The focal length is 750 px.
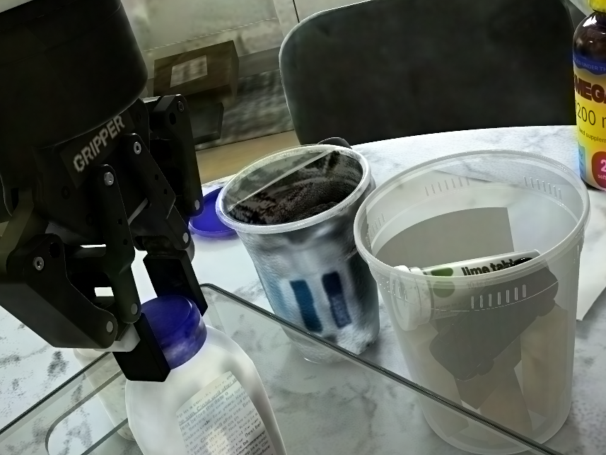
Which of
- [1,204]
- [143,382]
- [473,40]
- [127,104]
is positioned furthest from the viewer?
[1,204]

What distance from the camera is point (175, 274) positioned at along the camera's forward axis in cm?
35.7

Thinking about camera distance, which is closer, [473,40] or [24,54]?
[24,54]

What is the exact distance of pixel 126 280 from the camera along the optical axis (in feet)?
1.006

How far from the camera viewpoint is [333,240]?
450 millimetres

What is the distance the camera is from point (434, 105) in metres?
1.086

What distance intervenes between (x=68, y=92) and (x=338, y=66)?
33.10 inches

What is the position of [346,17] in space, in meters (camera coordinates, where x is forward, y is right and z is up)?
(1.014, 0.059, 0.283)

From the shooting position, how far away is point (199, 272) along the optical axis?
0.647m

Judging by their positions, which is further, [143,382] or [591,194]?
[591,194]

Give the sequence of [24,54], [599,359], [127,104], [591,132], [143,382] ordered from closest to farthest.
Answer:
[24,54]
[127,104]
[143,382]
[599,359]
[591,132]

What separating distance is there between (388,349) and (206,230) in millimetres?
256

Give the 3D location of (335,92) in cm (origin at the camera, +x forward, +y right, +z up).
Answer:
(110.3, 4.7, 19.8)

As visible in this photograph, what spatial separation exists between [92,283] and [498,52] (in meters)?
0.826

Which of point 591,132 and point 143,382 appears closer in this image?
point 143,382

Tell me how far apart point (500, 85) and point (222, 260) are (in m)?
0.579

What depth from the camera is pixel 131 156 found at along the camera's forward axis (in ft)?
1.007

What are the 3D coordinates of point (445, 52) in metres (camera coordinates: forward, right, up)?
(1.019, 0.192, 0.235)

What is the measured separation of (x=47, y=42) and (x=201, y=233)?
451 mm

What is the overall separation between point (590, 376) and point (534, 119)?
71.9cm

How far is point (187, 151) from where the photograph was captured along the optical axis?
355mm

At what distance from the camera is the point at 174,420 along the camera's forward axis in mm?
350

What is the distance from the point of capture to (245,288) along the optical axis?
1.999ft
